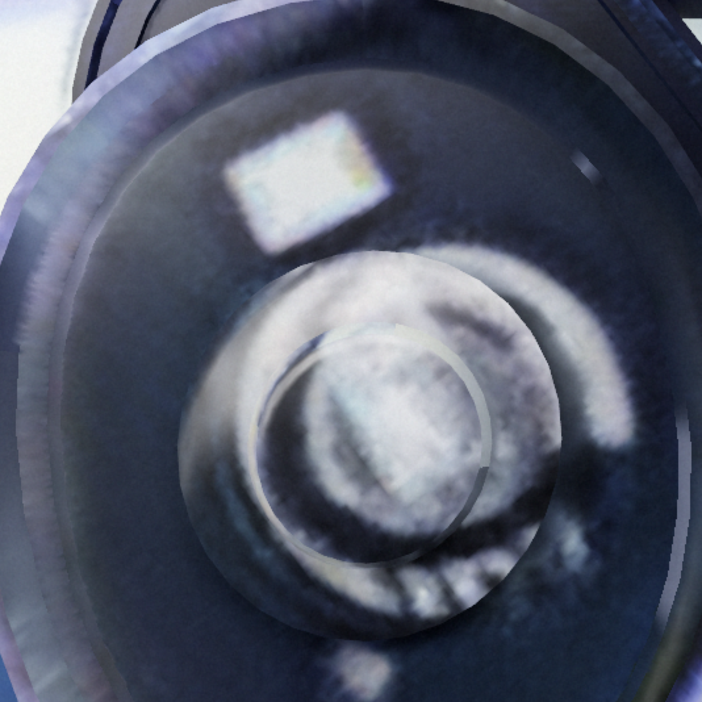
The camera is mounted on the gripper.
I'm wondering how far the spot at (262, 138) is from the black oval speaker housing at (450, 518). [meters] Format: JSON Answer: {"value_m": 0.045}
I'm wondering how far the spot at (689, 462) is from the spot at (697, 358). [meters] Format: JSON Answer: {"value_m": 0.011}
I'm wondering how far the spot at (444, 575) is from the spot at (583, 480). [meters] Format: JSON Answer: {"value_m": 0.019}
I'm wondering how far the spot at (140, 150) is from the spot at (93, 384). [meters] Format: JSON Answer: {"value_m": 0.026}
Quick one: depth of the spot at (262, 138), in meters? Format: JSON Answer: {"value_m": 0.086}
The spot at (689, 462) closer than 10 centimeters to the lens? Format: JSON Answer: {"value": true}
